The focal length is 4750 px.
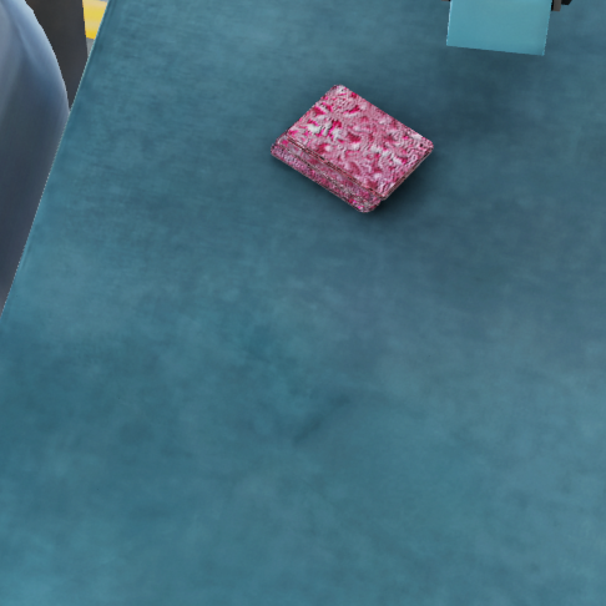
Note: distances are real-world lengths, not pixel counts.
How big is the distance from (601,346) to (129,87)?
400mm

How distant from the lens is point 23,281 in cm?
328.3

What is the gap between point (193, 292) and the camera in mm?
3275

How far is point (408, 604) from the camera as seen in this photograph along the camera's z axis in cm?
312.4

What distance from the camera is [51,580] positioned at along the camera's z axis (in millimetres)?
3141

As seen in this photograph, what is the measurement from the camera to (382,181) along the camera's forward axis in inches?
130.10

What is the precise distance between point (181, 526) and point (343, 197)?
0.950 feet

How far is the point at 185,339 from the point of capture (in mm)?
3251

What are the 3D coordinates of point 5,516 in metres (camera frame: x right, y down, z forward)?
(-0.198, 0.142, 3.171)

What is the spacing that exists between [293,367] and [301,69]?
25.9 centimetres

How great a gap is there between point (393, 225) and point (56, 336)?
9.78 inches

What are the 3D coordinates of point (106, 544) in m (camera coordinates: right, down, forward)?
(-0.130, 0.160, 3.156)

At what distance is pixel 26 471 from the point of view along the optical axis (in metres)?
3.191

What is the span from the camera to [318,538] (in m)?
3.155

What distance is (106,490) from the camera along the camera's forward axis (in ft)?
10.436

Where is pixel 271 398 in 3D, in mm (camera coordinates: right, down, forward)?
(-21, 65, 3221)
